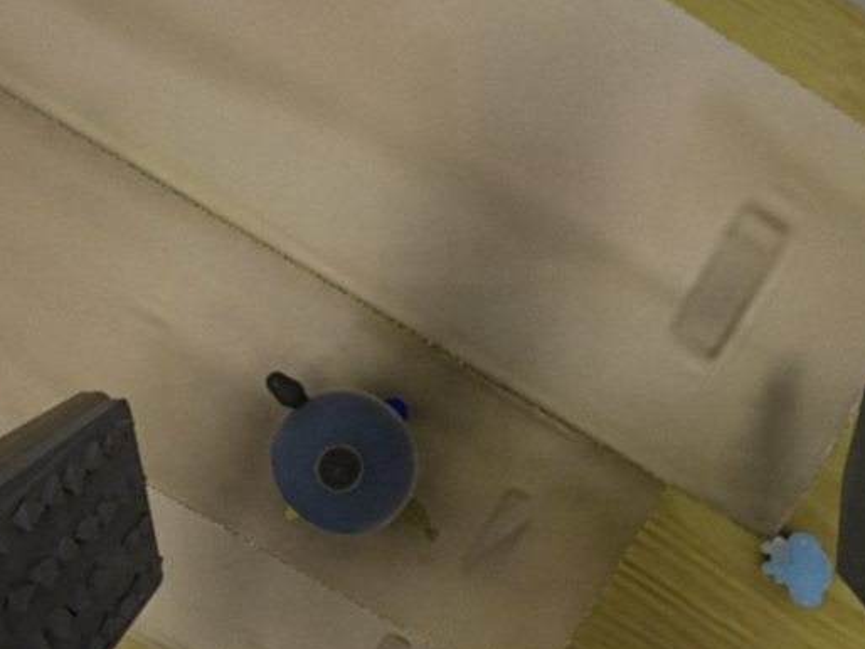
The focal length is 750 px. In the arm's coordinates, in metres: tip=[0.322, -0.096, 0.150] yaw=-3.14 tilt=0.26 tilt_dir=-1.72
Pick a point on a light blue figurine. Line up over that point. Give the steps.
Light blue figurine: at (803, 555)
Going straight down, the gripper lands at: (473, 418)
Offset right in the picture ≈ 0.116 m
Offset up in the picture ≈ -0.058 m
Picture right, in the arm's axes = (cos(yaw), sin(yaw)) = (cos(-3.14), sin(-3.14)) = (-1.000, -0.002)
Picture up, in the arm's axes = (-sin(yaw), cos(yaw)) = (0.002, -1.000)
Move = offset right × picture right + offset up × picture up = 0.116 × (-1.000, -0.002) + (-0.058) × (0.002, -1.000) = (-0.116, 0.058) m
New position = tip + move = (0.322, -0.096) + (-0.116, 0.058) = (0.206, -0.038) m
Length of the move = √((-0.116)² + 0.058²) = 0.130 m
Already lined up (within 0.02 m)? 0.130 ≥ 0.02, so no
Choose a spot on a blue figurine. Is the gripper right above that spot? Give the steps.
Blue figurine: at (330, 458)
Going straight down, the gripper lands at: (473, 418)
Offset right in the picture ≈ -0.025 m
Offset up in the picture ≈ -0.001 m
Picture right, in the arm's axes = (cos(yaw), sin(yaw)) = (cos(-3.14), sin(-3.14)) = (-1.000, -0.002)
Picture up, in the arm's axes = (-sin(yaw), cos(yaw)) = (0.002, -1.000)
Move = offset right × picture right + offset up × picture up = -0.025 × (-1.000, -0.002) + (-0.001) × (0.002, -1.000) = (0.025, 0.001) m
New position = tip + move = (0.322, -0.096) + (0.025, 0.001) = (0.347, -0.095) m
Length of the move = √(0.025² + 0.001²) = 0.025 m
Lined up (within 0.02 m)? 0.025 ≥ 0.02, so no
